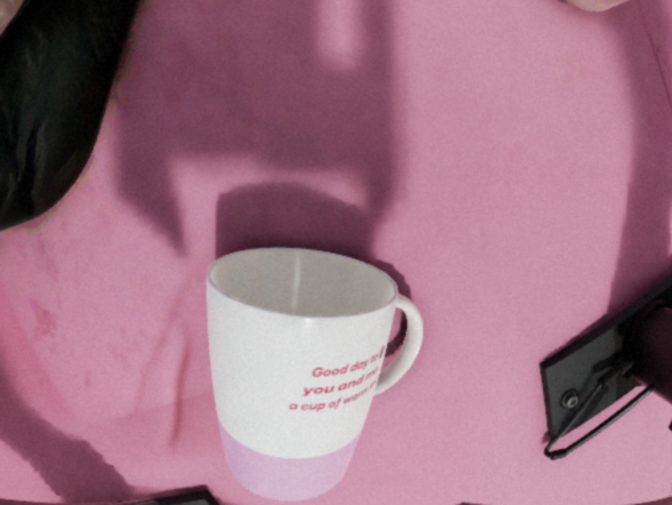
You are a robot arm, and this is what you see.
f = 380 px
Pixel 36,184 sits 167 mm from the camera.
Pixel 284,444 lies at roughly 138 mm from the camera.
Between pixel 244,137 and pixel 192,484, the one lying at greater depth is pixel 192,484.
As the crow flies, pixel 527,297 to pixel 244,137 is 194 mm.
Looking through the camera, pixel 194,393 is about 215 mm away.
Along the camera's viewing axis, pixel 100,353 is 208 mm out.
